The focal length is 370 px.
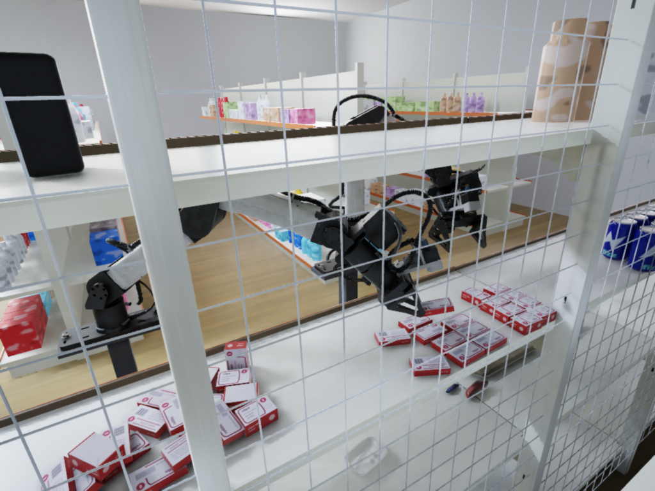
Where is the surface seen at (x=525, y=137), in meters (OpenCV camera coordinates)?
(0.312, -0.171, 0.580)

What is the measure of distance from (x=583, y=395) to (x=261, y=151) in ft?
3.806

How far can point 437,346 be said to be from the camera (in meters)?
0.716

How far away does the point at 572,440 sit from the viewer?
1.510 metres

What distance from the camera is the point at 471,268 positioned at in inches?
41.67

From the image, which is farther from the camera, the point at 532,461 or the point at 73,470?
the point at 532,461

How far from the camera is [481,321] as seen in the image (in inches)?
31.79

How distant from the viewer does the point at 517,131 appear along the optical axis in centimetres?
67.0

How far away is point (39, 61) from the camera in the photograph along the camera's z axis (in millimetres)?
340

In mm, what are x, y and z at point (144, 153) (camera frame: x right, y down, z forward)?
(-137, -69, 276)

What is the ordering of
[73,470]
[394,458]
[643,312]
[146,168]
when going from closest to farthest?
[146,168], [73,470], [394,458], [643,312]

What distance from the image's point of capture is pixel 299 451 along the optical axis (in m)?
0.523

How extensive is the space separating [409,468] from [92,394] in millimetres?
706

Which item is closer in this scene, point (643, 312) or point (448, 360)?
point (448, 360)

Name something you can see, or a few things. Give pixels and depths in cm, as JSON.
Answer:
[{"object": "paper clip box", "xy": [244, 374], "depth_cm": 64.2}]

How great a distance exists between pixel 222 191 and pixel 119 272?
0.499 m

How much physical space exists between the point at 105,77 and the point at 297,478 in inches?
35.73

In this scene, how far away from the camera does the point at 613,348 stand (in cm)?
126.8
